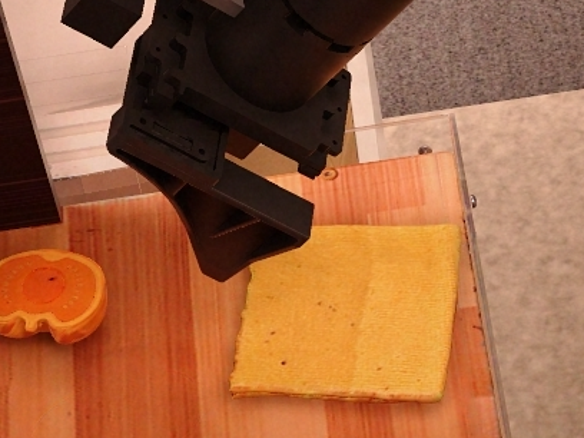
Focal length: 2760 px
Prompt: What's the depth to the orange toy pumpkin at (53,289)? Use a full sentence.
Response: Relative to the camera, the orange toy pumpkin at (53,289) sits at a depth of 1.35 m.

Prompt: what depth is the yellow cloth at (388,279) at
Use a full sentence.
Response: Measured from the camera, the yellow cloth at (388,279) is 1.35 m away.

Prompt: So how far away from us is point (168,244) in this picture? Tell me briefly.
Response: The distance from the camera to point (168,244) is 1.40 m.

